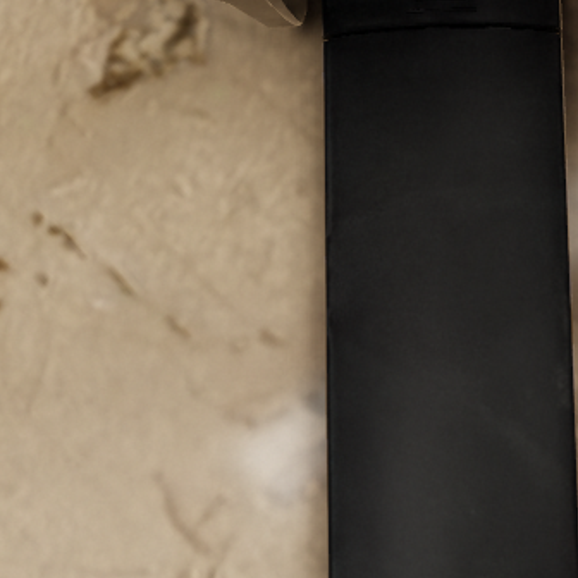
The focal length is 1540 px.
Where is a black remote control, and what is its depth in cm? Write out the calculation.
Pixel: (456, 236)
Edges: (325, 338), (572, 336)
Size in the image = √((572 − 325)² + (338 − 336)²) = 247 px
Real size ≈ 3.8 cm
Depth = focal length × real size ÷ size in the image = 1540 × 3.8 ÷ 247 = 23.7 cm
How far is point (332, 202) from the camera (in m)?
0.24
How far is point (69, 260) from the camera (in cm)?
25.2
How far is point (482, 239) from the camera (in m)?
0.24
